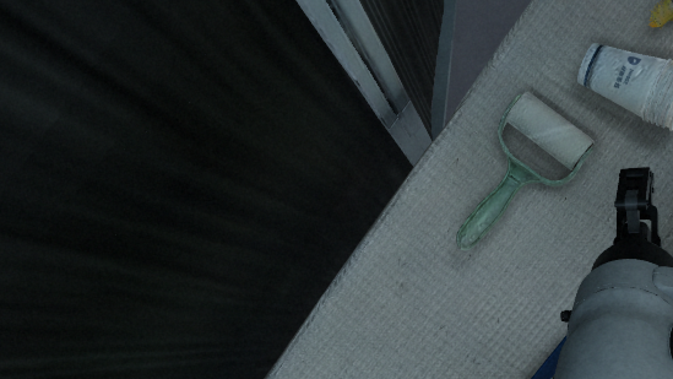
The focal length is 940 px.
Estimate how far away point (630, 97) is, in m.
1.07
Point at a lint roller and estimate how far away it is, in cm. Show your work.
Position in the image: (573, 146)
Edge pixels: (462, 250), (559, 115)
Apparent size = sqrt((559 - 462)^2 + (250 - 115)^2) = 166 px
True size: about 19.4 cm
Depth = focal length * true size / apparent size = 940 * 19.4 / 166 = 109.9 cm
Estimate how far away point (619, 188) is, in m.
0.79
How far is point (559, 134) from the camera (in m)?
1.09
